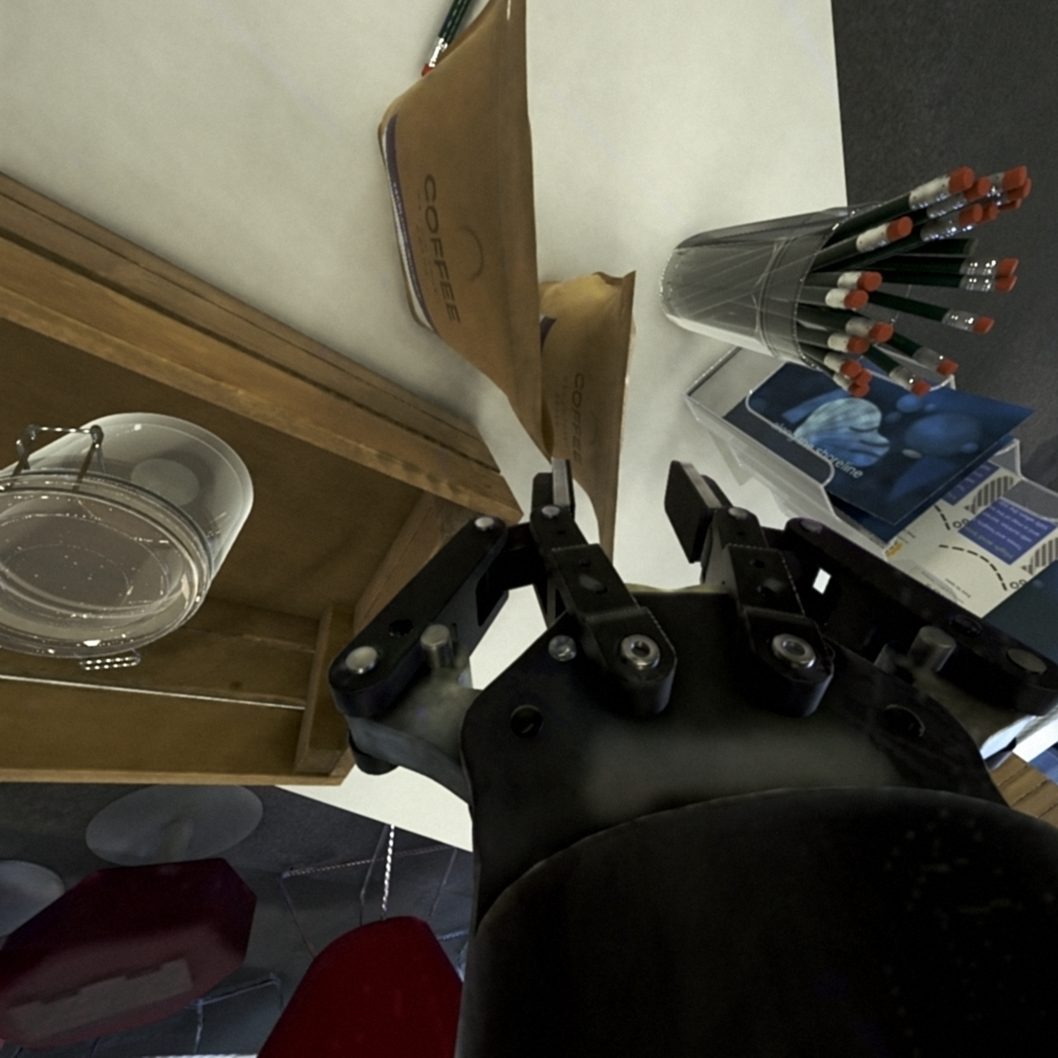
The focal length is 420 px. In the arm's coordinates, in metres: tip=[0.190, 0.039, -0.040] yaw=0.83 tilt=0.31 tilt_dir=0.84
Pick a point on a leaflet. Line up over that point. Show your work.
Leaflet: pixel (904, 449)
Spot straight below the gripper: (612, 477)
Gap right in the image ≈ 0.223 m
Gap up in the image ≈ -0.025 m (measured in the arm's xy plane; from this camera angle, the point appears above the landing spot)
Image right, in the arm's axes = (cos(yaw), sin(yaw)) = (cos(0.83), sin(0.83)) = (0.675, 0.738)
Image up, in the arm's axes = (-sin(yaw), cos(yaw)) = (-0.738, 0.675)
Move = gap right · image right + gap up · image up = 0.223 · (0.675, 0.738) + (-0.025) · (-0.738, 0.675) = (0.169, 0.148) m
Goal = tip + move = (0.190, 0.039) + (0.169, 0.148) = (0.359, 0.187) m
Length of the move = √(0.169² + 0.148²) = 0.225 m
Already lined up (within 0.02 m)? 0.225 ≥ 0.02, so no
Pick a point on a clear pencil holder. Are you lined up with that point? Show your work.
Clear pencil holder: pixel (703, 298)
Spot straight below the gripper: (612, 477)
Gap right in the image ≈ 0.117 m
Gap up in the image ≈ 0.057 m
Image right, in the arm's axes = (cos(yaw), sin(yaw)) = (cos(0.83), sin(0.83)) = (0.675, 0.738)
Image up, in the arm's axes = (-sin(yaw), cos(yaw)) = (-0.738, 0.675)
Move = gap right · image right + gap up · image up = 0.117 · (0.675, 0.738) + 0.057 · (-0.738, 0.675) = (0.037, 0.125) m
Goal = tip + move = (0.190, 0.039) + (0.037, 0.125) = (0.227, 0.164) m
Length of the move = √(0.037² + 0.125²) = 0.130 m
Lined up (within 0.02 m)? 0.130 ≥ 0.02, so no
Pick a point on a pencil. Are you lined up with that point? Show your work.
Pencil: pixel (912, 264)
Spot straight below the gripper: (612, 477)
Gap right in the image ≈ 0.178 m
Gap up in the image ≈ 0.078 m
Image right, in the arm's axes = (cos(yaw), sin(yaw)) = (cos(0.83), sin(0.83)) = (0.675, 0.738)
Image up, in the arm's axes = (-sin(yaw), cos(yaw)) = (-0.738, 0.675)
Move = gap right · image right + gap up · image up = 0.178 · (0.675, 0.738) + 0.078 · (-0.738, 0.675) = (0.063, 0.184) m
Goal = tip + move = (0.190, 0.039) + (0.063, 0.184) = (0.253, 0.223) m
Length of the move = √(0.063² + 0.184²) = 0.194 m
Lined up (within 0.02 m)? 0.194 ≥ 0.02, so no
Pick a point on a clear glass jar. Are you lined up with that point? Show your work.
Clear glass jar: pixel (118, 574)
Spot straight below the gripper: (612, 477)
Gap right in the image ≈ -0.211 m
Gap up in the image ≈ -0.054 m
Image right, in the arm's axes = (cos(yaw), sin(yaw)) = (cos(0.83), sin(0.83)) = (0.675, 0.738)
Image up, in the arm's axes = (-sin(yaw), cos(yaw)) = (-0.738, 0.675)
Move = gap right · image right + gap up · image up = -0.211 · (0.675, 0.738) + (-0.054) · (-0.738, 0.675) = (-0.103, -0.192) m
Goal = tip + move = (0.190, 0.039) + (-0.103, -0.192) = (0.087, -0.153) m
Length of the move = √((-0.103)² + (-0.192)²) = 0.218 m
Lined up (within 0.02 m)? 0.218 ≥ 0.02, so no
